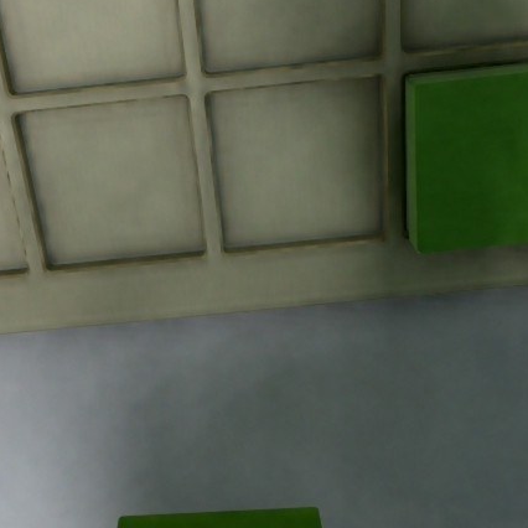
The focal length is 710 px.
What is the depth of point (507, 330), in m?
0.127
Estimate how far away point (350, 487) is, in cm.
14.0
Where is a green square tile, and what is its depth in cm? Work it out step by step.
Location: (492, 141)
Edges: (496, 68), (514, 244)
Size in pixels = √((514 − 496)² + (244 − 68)²) = 177 px
Real size ≈ 2.6 cm
Distance from the camera = focal length × real size ÷ size in pixels = 710 × 2.6 ÷ 177 = 10.4 cm
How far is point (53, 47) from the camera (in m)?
0.105
